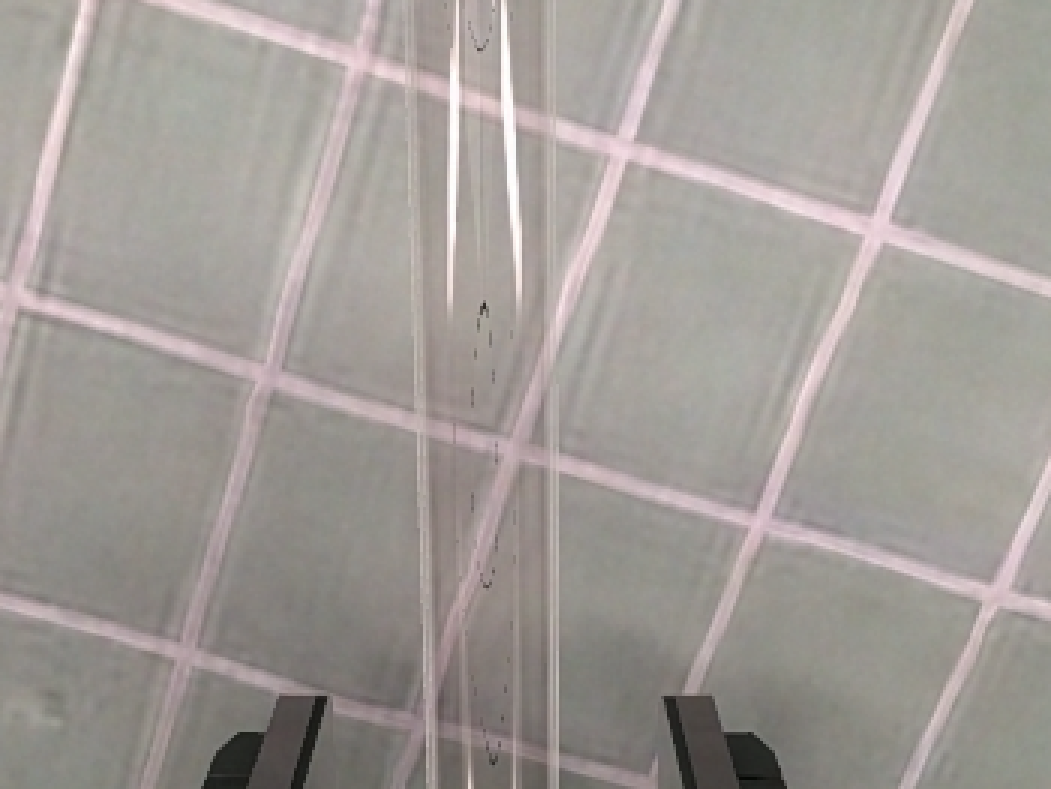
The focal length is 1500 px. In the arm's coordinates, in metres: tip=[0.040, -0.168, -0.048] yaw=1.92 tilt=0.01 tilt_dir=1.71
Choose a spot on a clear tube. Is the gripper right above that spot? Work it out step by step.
Clear tube: at (496, 655)
Going straight down, the gripper lands at: (495, 718)
Offset right in the picture ≈ -0.001 m
Offset up in the picture ≈ 0.010 m
Picture right, in the arm's axes = (cos(yaw), sin(yaw)) = (cos(1.92), sin(1.92)) = (-0.342, 0.940)
Picture up, in the arm's axes = (-sin(yaw), cos(yaw)) = (-0.940, -0.342)
Move = offset right × picture right + offset up × picture up = -0.001 × (-0.342, 0.940) + 0.010 × (-0.940, -0.342) = (-0.009, -0.004) m
New position = tip + move = (0.040, -0.168) + (-0.009, -0.004) = (0.031, -0.172) m
Length of the move = √((-0.009)² + (-0.004)²) = 0.010 m
Lined up (within 0.02 m)? 0.010 < 0.02, so yes
